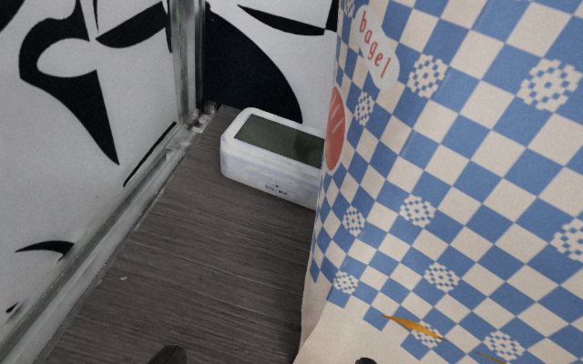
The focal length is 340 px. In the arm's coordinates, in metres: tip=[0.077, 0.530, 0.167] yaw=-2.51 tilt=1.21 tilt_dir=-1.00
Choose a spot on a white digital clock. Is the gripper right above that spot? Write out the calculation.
White digital clock: at (289, 147)
Spot straight below the gripper: below the picture
Gap right in the picture ≈ 0.009 m
Gap up in the picture ≈ 0.235 m
Picture right, in the arm's axes = (cos(yaw), sin(yaw)) = (cos(-2.51), sin(-2.51)) = (-0.807, -0.590)
Picture up, in the arm's axes = (-sin(yaw), cos(yaw)) = (0.590, -0.807)
Move = gap right × picture right + gap up × picture up = 0.009 × (-0.807, -0.590) + 0.235 × (0.590, -0.807) = (0.131, -0.195) m
Goal = tip + move = (0.077, 0.530) + (0.131, -0.195) = (0.208, 0.335) m
Length of the move = √(0.131² + (-0.195)²) = 0.235 m
Lined up (within 0.02 m)? 0.235 ≥ 0.02, so no
